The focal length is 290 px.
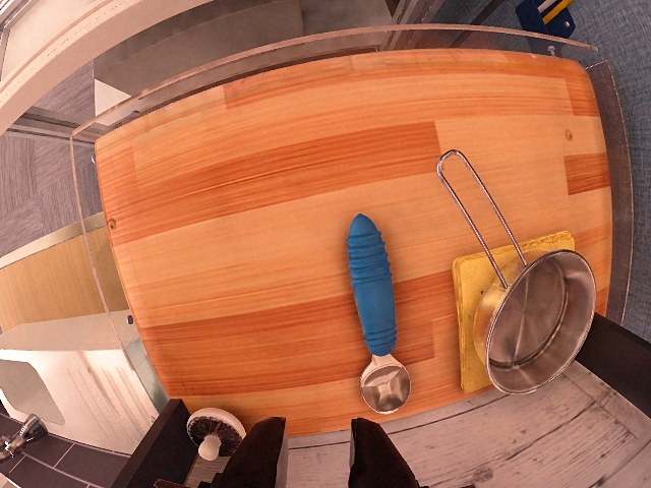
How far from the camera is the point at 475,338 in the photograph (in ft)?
0.526

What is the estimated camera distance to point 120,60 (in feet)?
0.989

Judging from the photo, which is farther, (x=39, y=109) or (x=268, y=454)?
(x=39, y=109)

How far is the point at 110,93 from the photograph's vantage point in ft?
1.465

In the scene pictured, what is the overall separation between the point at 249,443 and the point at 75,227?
0.312m

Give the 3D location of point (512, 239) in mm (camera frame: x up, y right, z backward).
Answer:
(2, 97, -129)

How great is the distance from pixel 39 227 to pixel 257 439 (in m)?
1.181

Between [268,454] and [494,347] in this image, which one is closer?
[268,454]

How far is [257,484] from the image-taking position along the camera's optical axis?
0.060 meters

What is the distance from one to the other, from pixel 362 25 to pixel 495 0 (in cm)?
27.6

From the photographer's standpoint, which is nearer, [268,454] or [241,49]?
[268,454]

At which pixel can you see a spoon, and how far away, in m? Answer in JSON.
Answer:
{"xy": [379, 380], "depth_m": 0.177}

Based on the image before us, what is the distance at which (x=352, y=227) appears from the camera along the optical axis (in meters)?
0.152

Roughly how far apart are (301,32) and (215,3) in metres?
0.156

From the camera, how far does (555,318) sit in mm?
168

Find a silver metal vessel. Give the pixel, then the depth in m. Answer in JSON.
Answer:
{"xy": [552, 315], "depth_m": 0.167}

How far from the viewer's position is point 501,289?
0.143 metres

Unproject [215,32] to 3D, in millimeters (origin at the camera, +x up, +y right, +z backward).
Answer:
(318, -165, -329)

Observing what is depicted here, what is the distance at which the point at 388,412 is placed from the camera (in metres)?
0.177
